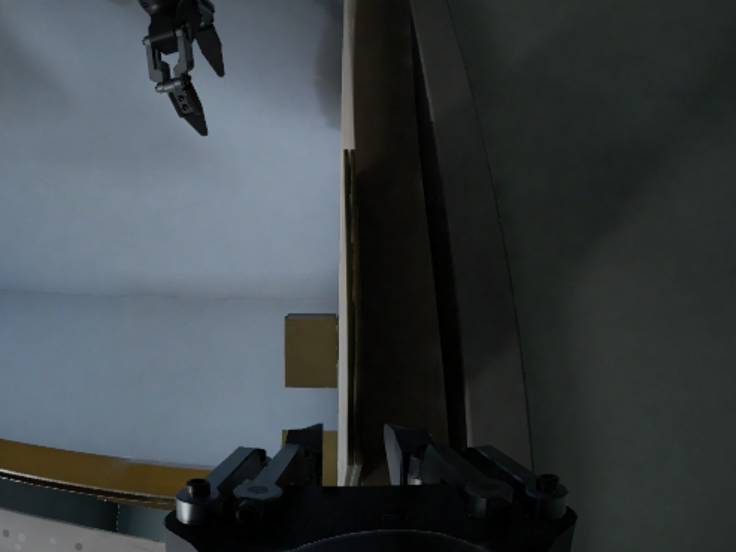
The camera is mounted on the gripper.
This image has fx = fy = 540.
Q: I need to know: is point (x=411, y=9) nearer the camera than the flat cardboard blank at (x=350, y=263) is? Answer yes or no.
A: No.
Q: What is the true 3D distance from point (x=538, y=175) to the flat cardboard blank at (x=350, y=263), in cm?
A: 17.3cm.
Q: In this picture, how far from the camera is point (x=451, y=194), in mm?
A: 335mm.
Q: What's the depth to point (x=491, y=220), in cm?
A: 32.8cm.
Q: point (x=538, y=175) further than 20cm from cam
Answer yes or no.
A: Yes.
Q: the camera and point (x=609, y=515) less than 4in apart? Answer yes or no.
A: No.
